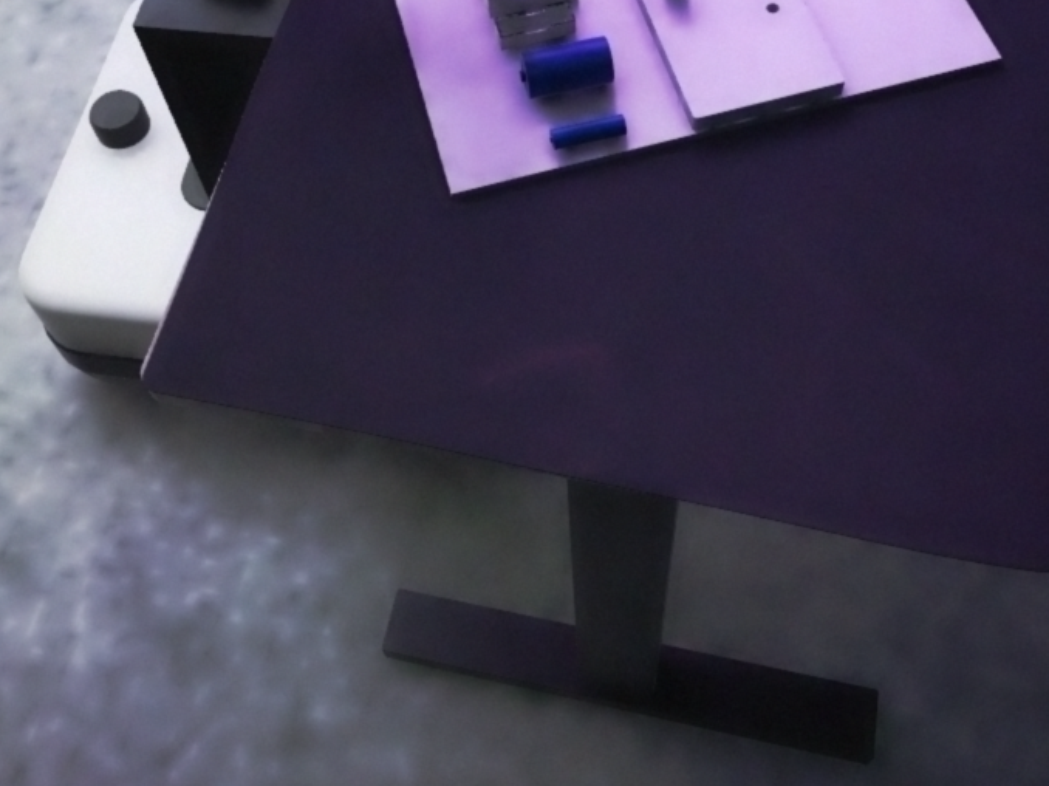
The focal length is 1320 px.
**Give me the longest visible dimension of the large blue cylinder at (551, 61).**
6.3 cm

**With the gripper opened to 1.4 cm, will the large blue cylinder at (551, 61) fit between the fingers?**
nope

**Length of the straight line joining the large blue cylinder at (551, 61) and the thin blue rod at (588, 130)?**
5.4 cm

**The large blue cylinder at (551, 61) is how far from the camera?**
88.1 cm

